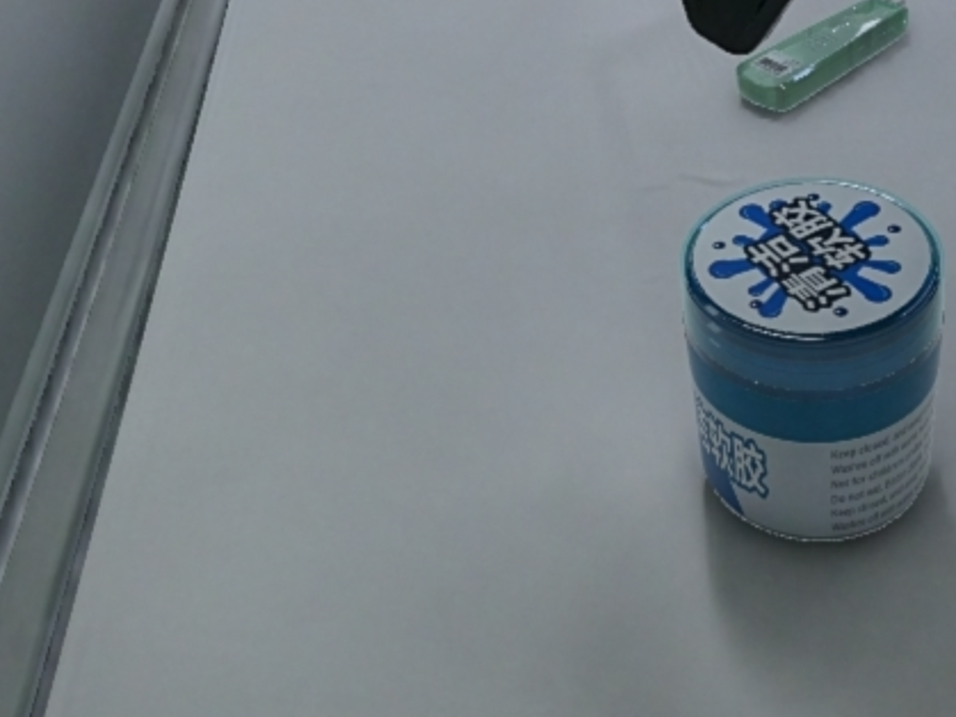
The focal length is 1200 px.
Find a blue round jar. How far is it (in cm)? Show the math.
Position in the image: (847, 460)
Edges: (698, 434), (932, 424)
Apparent span = √((932 − 698)² + (434 − 424)²) = 234 px
Actual span ≈ 6.1 cm
Distance from the camera = focal length × actual span ÷ apparent span = 1200 × 6.1 ÷ 234 = 31.3 cm
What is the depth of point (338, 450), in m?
0.377
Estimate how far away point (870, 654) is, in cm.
29.7
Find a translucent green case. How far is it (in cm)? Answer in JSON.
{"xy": [797, 55], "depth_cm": 49.5}
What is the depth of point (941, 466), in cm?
33.8
